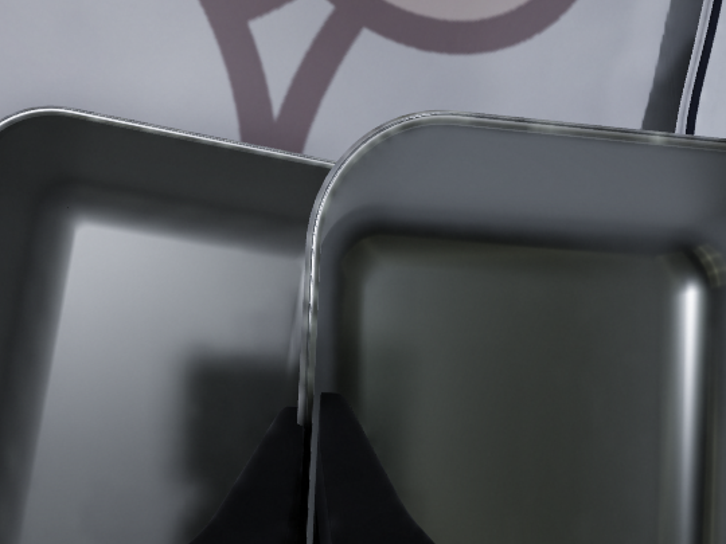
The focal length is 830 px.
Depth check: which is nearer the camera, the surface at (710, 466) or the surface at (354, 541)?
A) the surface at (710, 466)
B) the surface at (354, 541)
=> B)
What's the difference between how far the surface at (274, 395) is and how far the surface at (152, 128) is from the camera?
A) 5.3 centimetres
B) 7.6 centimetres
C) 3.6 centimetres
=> A)
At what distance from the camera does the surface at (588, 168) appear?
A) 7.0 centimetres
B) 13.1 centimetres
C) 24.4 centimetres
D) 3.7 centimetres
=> B)
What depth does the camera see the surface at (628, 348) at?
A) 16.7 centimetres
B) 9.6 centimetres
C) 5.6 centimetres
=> A)
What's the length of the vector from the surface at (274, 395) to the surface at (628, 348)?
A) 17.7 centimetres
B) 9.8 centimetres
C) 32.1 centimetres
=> B)
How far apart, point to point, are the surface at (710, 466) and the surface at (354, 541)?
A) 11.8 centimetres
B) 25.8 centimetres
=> A)
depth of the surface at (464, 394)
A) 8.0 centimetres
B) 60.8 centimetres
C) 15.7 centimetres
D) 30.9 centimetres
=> C)
